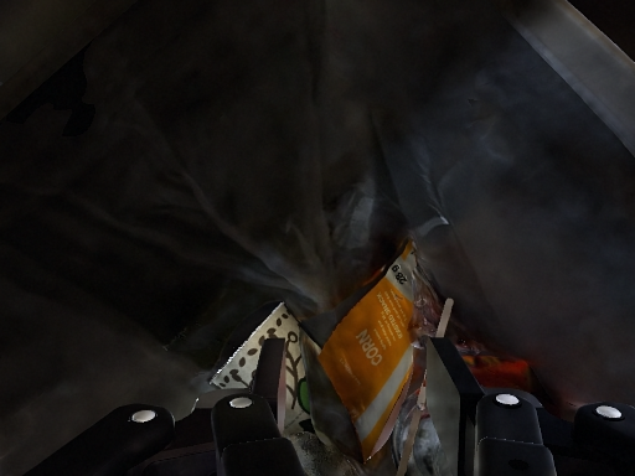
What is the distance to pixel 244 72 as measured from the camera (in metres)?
0.373

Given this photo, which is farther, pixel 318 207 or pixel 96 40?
pixel 318 207

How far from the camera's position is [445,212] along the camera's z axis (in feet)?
1.166

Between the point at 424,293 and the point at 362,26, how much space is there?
199 mm

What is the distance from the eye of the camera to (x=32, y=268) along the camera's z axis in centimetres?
39.0

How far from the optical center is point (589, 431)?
0.363ft

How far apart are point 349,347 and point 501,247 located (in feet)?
0.412

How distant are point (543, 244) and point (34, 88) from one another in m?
0.323

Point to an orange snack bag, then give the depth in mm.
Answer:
[383, 355], 397 mm

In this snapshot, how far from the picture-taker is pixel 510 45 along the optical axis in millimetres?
230

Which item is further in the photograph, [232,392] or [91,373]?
[91,373]

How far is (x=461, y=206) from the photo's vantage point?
1.063 feet

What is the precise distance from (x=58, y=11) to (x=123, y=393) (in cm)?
43.4

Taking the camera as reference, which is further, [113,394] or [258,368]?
[113,394]

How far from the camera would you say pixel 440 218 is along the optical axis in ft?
1.200

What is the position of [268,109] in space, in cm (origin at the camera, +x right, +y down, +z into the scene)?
(-3.2, -8.4, 37.9)

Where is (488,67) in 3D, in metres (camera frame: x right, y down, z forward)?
(0.073, -0.073, 0.247)

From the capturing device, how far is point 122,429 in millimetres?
109
